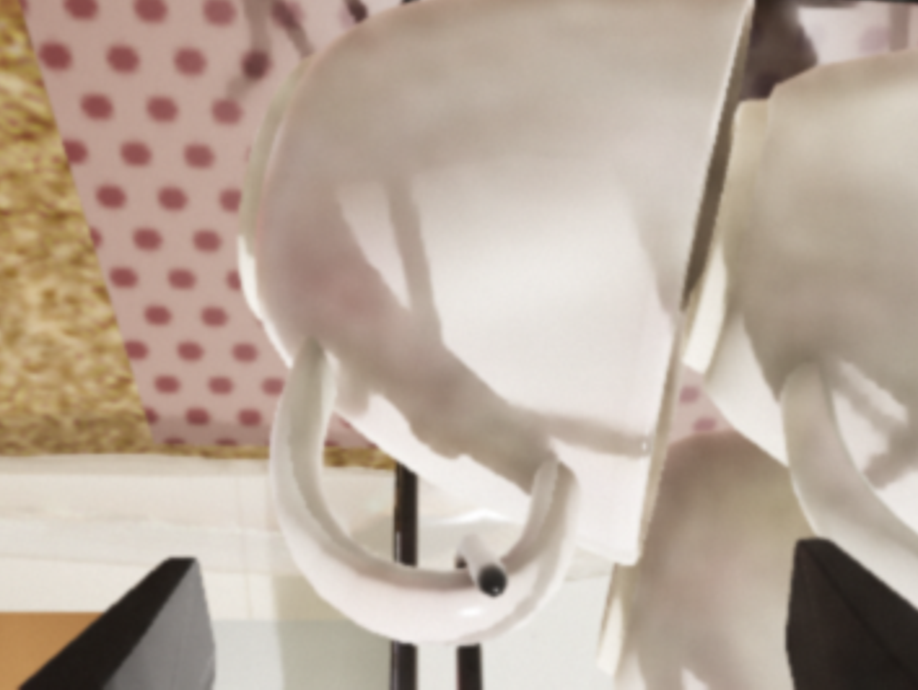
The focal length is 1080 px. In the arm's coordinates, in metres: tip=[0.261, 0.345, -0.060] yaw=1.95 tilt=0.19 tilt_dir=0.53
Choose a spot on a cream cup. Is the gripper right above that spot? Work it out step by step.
Cream cup: at (421, 260)
Going straight down, the gripper lands at: (487, 418)
Gap right in the image: about -0.007 m
Gap up in the image: about 0.016 m
Image right, in the arm's axes = (cos(yaw), sin(yaw)) = (cos(1.95), sin(1.95)) = (-0.370, 0.929)
Image up, in the arm's axes = (-sin(yaw), cos(yaw)) = (-0.929, -0.370)
Move = gap right * image right + gap up * image up = -0.007 * (-0.370, 0.929) + 0.016 * (-0.929, -0.370) = (-0.012, -0.012) m
New position = tip + move = (0.261, 0.345) + (-0.012, -0.012) = (0.249, 0.333) m
Distance to move = sqrt((-0.012)^2 + (-0.012)^2) = 0.017 m
Lined up (within 0.02 m)? 0.017 < 0.02, so yes
